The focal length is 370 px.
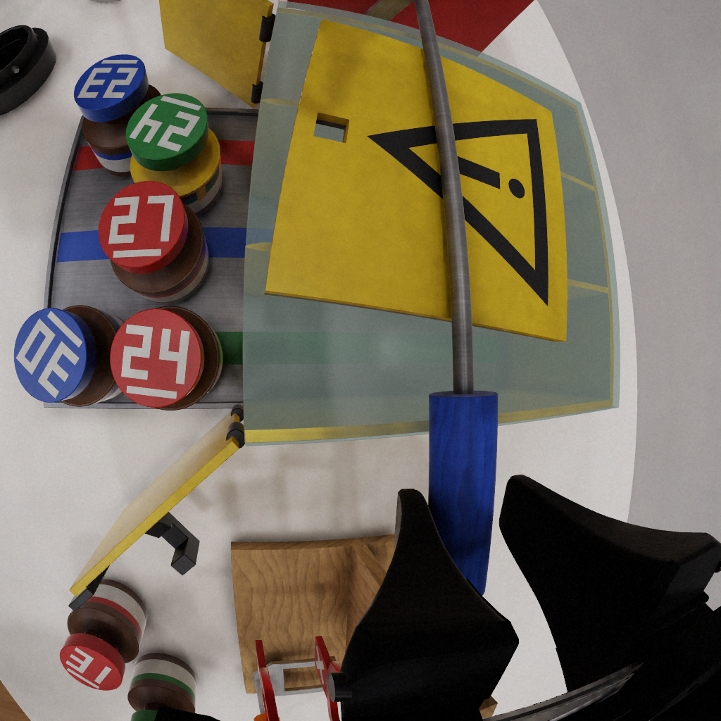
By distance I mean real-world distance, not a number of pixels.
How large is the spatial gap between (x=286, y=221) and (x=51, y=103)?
221 mm

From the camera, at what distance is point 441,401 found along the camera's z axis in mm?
98

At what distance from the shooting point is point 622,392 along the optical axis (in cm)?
27.7

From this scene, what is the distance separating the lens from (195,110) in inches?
4.38

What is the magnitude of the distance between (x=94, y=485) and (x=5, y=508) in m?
0.07

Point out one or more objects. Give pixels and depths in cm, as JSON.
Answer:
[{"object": "blue-topped cylinder", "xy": [77, 337], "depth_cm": 10.1}, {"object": "red-topped cylinder", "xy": [165, 242], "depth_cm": 11.0}]

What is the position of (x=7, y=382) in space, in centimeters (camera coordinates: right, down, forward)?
(-19.2, 1.2, 13.7)

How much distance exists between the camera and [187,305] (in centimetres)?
16.6

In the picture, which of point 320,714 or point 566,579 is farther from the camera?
point 320,714

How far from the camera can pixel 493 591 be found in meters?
0.23

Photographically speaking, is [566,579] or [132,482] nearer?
[566,579]

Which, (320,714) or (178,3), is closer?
(178,3)

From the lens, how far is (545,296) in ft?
0.39

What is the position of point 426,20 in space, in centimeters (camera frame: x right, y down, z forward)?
(2.6, -13.3, 10.1)

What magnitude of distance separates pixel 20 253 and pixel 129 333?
12.6 centimetres

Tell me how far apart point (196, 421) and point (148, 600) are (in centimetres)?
11.7

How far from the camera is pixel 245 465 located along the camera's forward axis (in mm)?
181

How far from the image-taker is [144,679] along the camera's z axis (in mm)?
131
